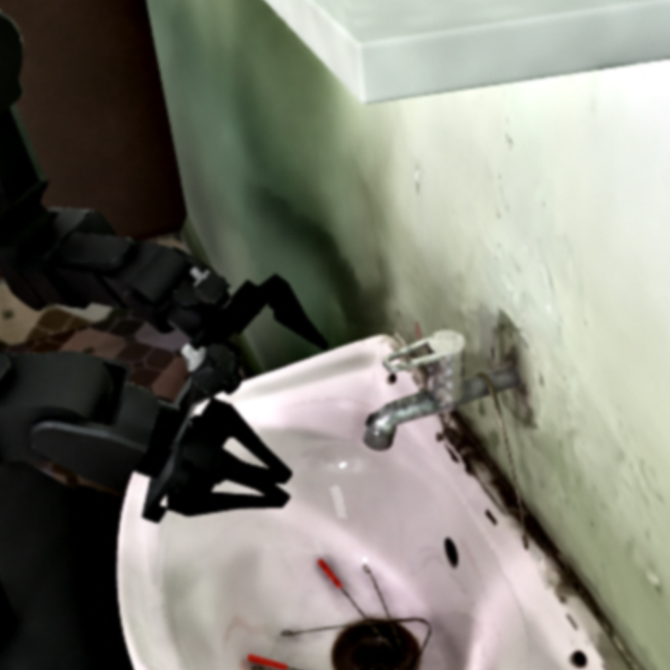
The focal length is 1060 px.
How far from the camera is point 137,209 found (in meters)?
2.351

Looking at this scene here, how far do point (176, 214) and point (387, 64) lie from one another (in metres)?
2.095

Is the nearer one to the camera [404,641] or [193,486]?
[193,486]

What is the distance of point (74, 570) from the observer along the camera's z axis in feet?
5.250

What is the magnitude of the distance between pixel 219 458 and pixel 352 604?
0.262m

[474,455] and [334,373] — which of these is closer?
[474,455]

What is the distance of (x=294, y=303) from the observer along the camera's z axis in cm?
106.7

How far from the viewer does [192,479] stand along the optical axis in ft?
2.501

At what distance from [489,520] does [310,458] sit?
20.0 cm

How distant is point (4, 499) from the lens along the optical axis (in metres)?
1.724

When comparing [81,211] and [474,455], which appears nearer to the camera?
[474,455]

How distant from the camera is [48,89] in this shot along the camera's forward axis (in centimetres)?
211.8

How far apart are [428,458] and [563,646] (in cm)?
20.9

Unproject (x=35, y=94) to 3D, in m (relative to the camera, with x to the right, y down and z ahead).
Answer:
(-0.613, -0.491, 2.114)

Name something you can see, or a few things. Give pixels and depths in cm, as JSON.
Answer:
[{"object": "metal faucet handle", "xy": [453, 380], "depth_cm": 71.8}]

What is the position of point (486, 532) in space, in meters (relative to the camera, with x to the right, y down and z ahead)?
(0.114, 0.149, 0.818)

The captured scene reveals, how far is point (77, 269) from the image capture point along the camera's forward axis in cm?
116.8

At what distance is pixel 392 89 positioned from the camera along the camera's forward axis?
347 mm
